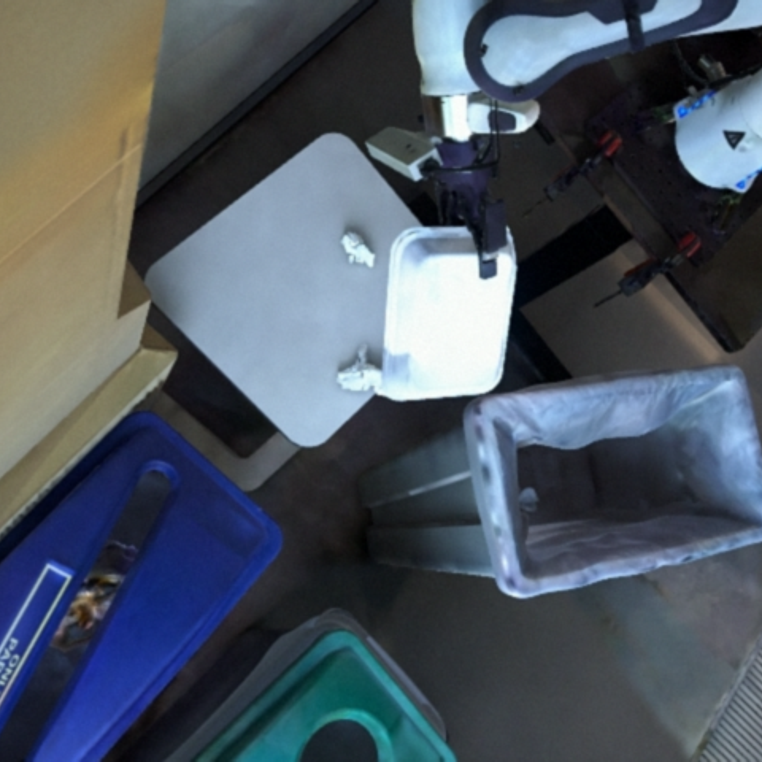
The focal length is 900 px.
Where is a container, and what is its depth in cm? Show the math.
Location: (443, 337)
Endpoints: (443, 396), (455, 227)
Size in pixels = √((455 - 443)² + (396 - 227)²) = 169 px
Physical size ≈ 21.4 cm
Distance = focal length × physical size / size in pixels = 900 × 21.4 / 169 = 114.0 cm
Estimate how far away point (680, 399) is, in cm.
145.3
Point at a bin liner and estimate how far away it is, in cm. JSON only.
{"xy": [673, 465], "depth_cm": 153.9}
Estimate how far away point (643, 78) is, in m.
1.53
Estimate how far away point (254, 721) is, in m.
1.20
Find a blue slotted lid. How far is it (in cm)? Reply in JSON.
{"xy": [5, 594], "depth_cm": 110.4}
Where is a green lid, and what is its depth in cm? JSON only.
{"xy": [338, 656], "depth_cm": 124.1}
